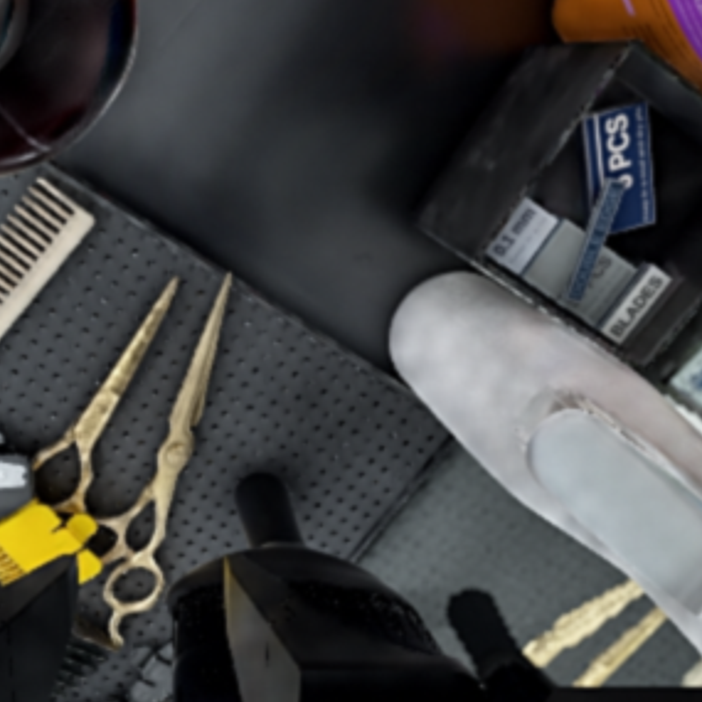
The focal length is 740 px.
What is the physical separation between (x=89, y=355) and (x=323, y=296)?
10.5cm

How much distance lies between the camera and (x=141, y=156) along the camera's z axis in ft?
0.925

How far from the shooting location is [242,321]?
1.030 feet

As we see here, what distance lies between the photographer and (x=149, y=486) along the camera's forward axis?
1.059ft

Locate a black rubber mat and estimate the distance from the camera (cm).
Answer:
[114, 289], 29.2 cm

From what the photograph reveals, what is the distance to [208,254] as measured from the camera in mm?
305

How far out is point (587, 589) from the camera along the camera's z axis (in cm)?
27.3

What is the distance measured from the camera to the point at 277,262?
0.315 m

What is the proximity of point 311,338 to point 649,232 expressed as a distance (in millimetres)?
135

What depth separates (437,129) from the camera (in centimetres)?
31.4

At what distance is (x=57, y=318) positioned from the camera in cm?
29.0

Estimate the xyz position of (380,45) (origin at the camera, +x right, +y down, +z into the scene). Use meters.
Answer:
(0.008, -0.121, 0.295)

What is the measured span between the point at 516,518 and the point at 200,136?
19.5 centimetres

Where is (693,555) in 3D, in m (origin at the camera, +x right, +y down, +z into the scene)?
(0.066, 0.041, 0.173)

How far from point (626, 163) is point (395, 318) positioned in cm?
10.3
